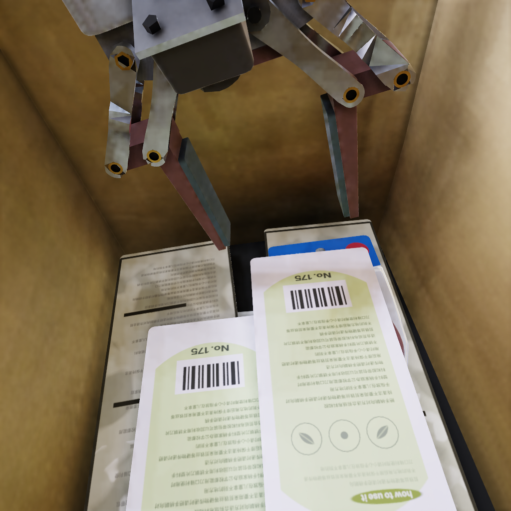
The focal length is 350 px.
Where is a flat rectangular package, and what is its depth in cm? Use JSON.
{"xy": [330, 435], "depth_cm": 17.6}
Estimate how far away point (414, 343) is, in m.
0.228
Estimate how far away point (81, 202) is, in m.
0.254
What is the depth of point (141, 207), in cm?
28.3
